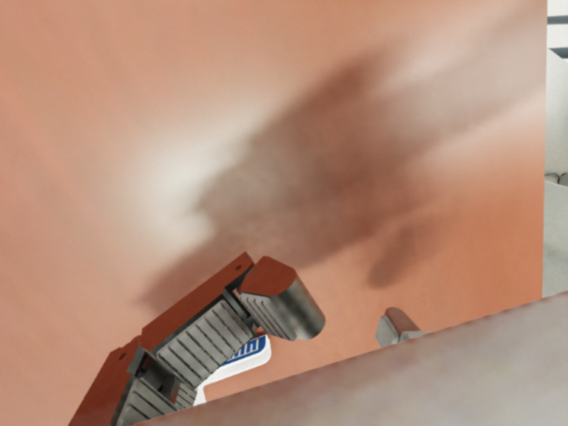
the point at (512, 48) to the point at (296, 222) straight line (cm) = 16.5
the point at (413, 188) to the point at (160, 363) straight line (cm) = 17.6
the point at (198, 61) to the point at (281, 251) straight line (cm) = 12.8
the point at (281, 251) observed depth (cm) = 19.8
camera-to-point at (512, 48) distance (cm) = 16.1
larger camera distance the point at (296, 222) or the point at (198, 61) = point at (296, 222)
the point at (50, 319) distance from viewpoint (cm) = 20.0
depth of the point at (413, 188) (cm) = 18.9
